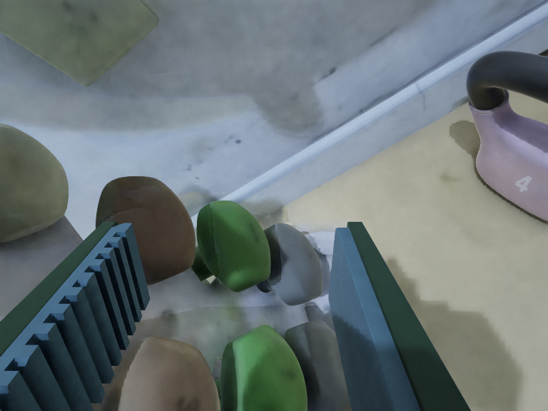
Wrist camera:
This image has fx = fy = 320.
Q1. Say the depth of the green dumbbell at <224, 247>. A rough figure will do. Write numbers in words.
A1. Twenty-five centimetres

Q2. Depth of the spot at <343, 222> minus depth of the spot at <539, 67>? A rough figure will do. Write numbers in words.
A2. Twenty-two centimetres

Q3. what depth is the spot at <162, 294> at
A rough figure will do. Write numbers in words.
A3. Twenty-two centimetres

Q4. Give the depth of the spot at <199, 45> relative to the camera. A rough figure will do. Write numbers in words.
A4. Twenty-six centimetres

